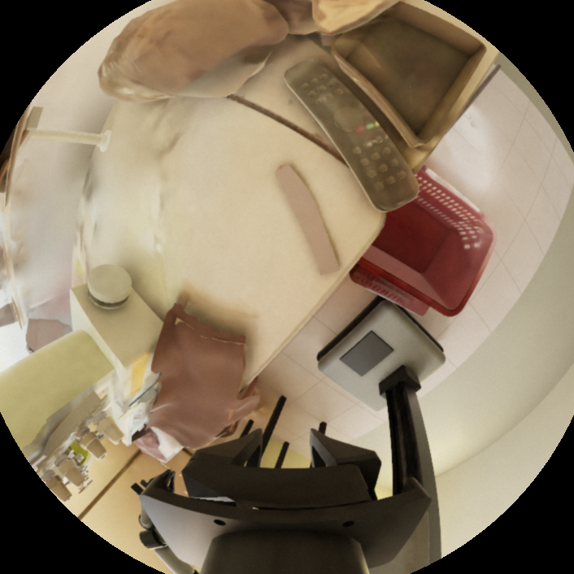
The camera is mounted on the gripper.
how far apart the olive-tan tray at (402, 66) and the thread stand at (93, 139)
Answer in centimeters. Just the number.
47.0
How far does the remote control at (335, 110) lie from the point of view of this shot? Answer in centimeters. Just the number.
14.3
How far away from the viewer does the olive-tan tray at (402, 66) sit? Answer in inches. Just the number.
4.5
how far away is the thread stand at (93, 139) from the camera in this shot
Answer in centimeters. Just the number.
20.7
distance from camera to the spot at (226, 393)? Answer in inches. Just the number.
10.5
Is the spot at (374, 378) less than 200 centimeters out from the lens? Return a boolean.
True
